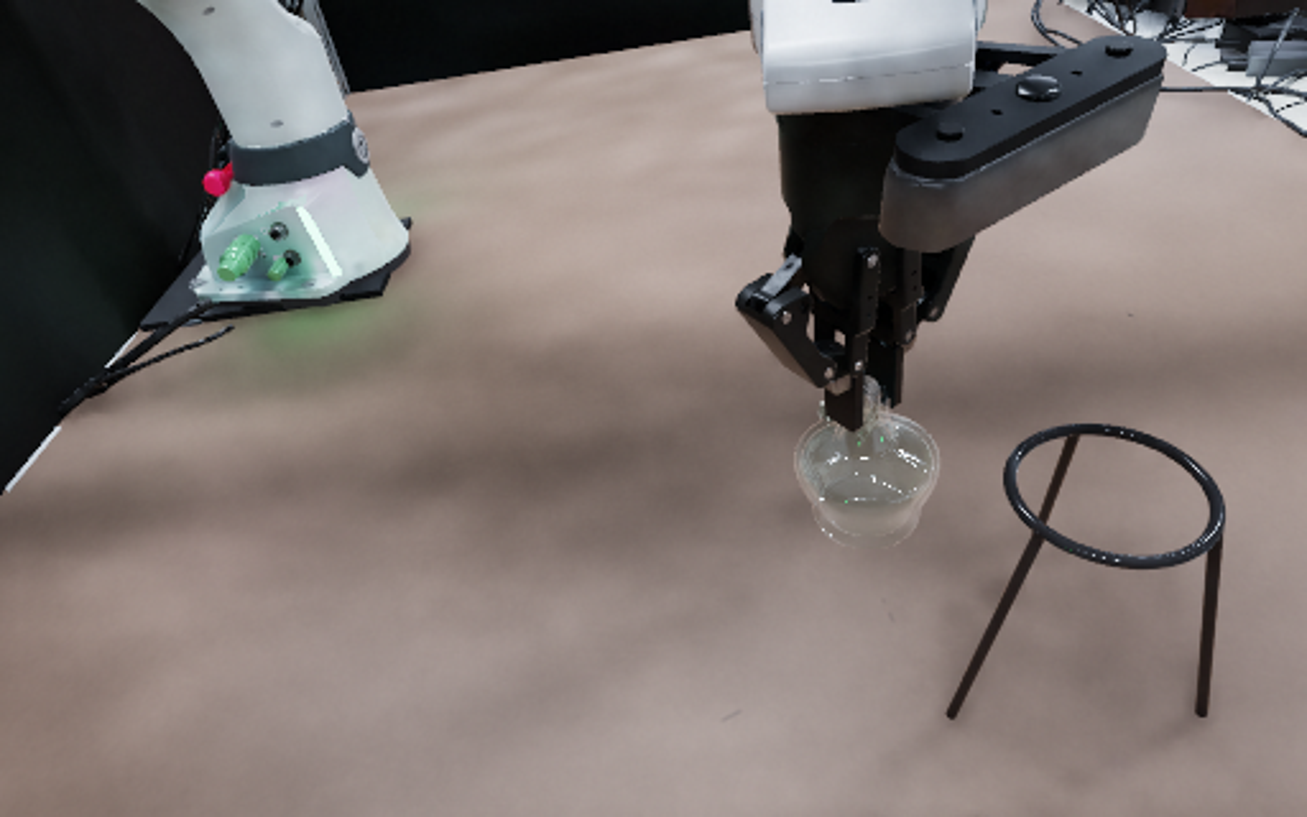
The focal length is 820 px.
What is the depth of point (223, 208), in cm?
81.7
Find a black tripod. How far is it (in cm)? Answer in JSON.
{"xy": [1083, 430], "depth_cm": 36.9}
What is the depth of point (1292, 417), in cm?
53.2
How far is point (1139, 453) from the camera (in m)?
0.526
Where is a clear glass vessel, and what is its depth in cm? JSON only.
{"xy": [884, 458], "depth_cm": 43.5}
